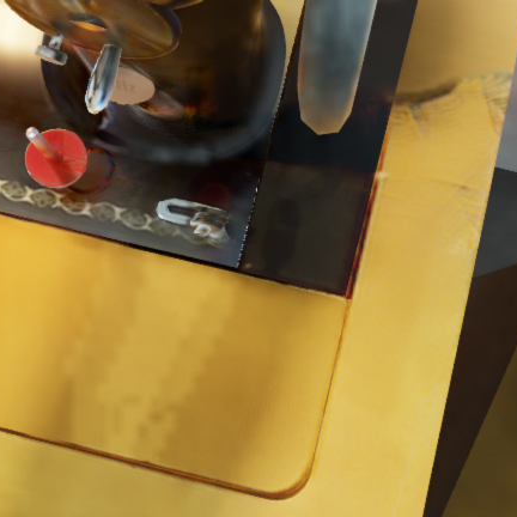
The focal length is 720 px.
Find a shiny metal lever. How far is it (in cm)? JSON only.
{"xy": [102, 70], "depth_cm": 22.8}
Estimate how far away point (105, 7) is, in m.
0.20
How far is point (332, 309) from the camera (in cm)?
31.8
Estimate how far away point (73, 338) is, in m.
0.32
